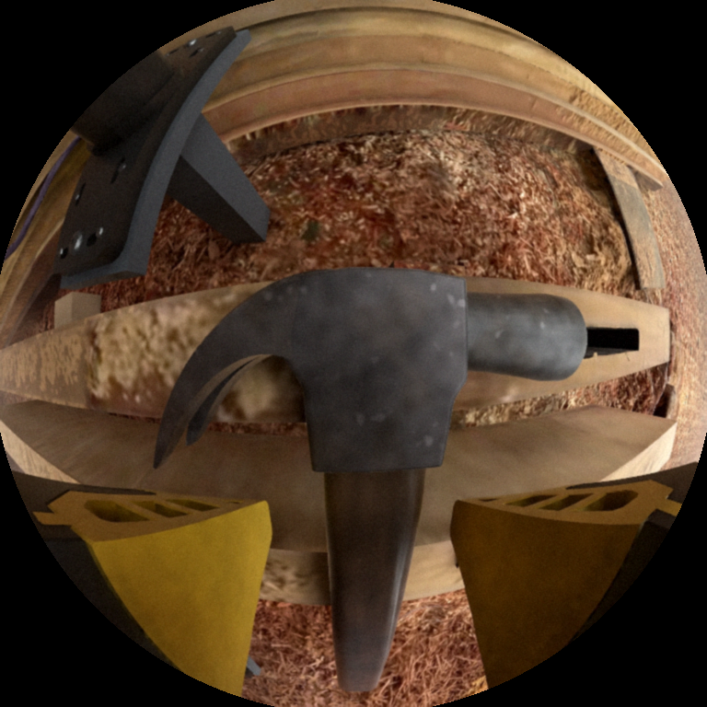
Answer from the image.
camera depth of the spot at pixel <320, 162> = 25.3 cm
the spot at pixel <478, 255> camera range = 26.0 cm
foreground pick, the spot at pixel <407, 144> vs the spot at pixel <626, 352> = the spot at pixel <626, 352>
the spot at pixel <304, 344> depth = 4.9 cm
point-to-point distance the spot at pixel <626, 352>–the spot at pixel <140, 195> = 25.8 cm
